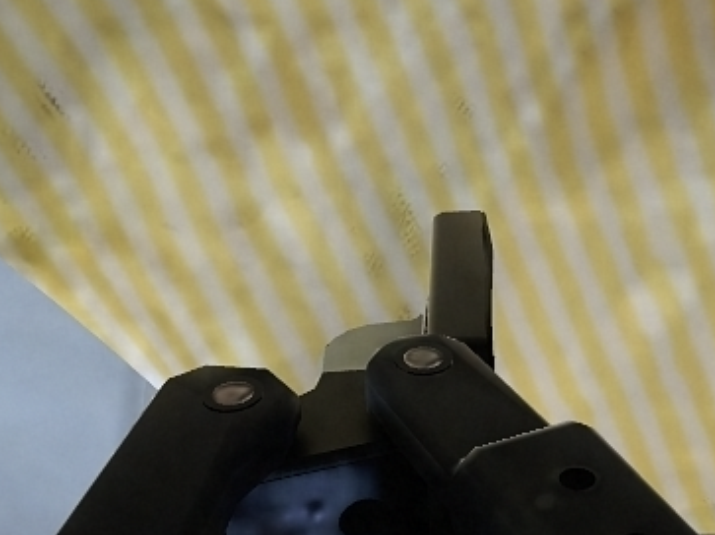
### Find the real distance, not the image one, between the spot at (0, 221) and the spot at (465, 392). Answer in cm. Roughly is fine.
13

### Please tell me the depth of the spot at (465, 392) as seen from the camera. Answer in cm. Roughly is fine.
12

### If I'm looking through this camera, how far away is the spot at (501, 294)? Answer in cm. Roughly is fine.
22

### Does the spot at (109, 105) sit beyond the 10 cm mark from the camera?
Yes

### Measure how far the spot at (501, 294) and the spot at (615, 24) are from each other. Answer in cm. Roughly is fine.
5

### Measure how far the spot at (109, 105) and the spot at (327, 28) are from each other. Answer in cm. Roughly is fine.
4

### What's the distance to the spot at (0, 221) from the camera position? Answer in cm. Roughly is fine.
22

